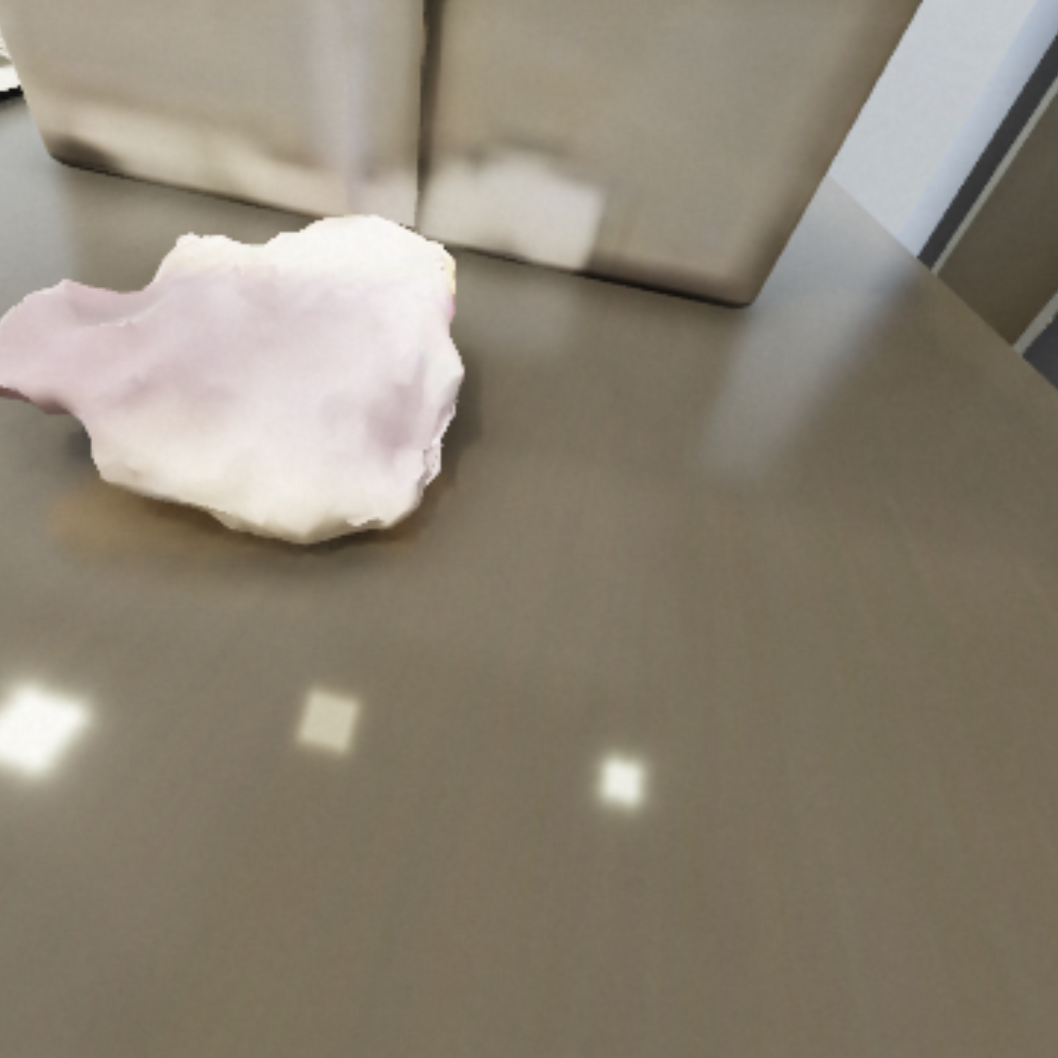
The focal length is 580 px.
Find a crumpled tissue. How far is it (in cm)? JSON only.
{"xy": [171, 380], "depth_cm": 7.2}
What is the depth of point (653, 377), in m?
0.139
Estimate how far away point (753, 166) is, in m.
0.155
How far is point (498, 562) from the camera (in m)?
0.085
